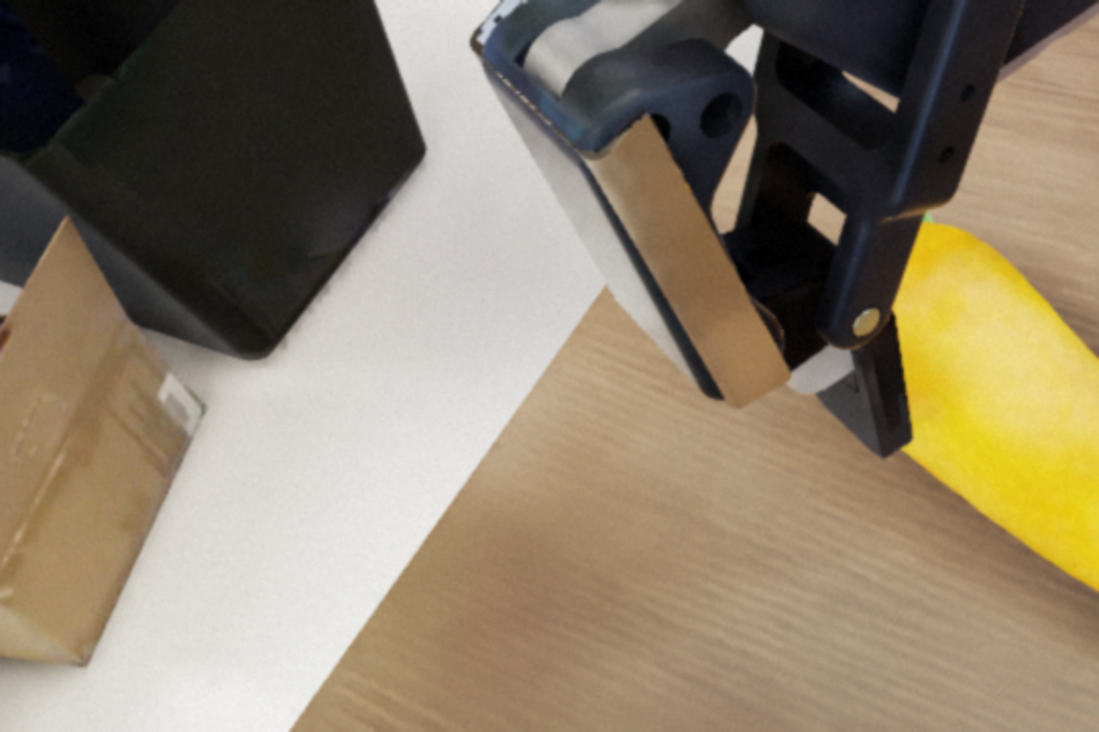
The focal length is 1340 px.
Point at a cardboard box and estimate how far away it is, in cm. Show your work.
Pixel: (35, 423)
Edges: (77, 234), (77, 666)
Apparent span = 666 - 234 = 432 px
Real span ≈ 38.1 cm
Depth = focal length · real span / apparent span = 1340 · 38.1 / 432 = 118.2 cm
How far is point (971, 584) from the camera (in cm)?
26.3
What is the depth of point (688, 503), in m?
0.292
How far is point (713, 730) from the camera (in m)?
0.260
